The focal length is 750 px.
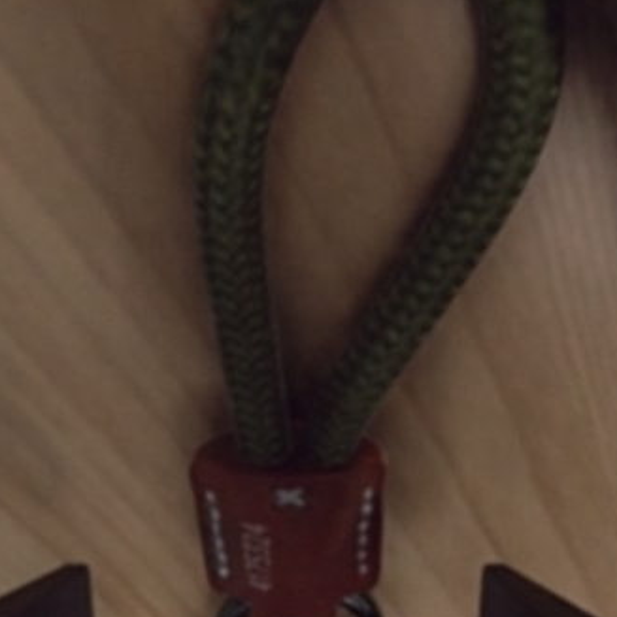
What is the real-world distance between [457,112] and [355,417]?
0.04m

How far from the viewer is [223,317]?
0.265 feet

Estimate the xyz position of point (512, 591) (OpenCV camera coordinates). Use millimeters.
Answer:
(23, 32, 84)

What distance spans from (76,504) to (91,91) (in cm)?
6.4

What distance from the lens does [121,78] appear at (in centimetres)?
7.6

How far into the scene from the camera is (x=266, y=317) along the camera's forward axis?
0.270 feet

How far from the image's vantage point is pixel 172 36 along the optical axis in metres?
0.07

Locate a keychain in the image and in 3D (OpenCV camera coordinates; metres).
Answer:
(259, 519), at (-0.006, 0.028, 0.098)

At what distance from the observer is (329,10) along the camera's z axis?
72 mm

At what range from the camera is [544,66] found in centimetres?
6.7

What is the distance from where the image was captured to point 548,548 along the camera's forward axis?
0.12m

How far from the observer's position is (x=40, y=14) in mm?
72

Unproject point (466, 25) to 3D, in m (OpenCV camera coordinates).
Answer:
(0.015, -0.027, 0.072)
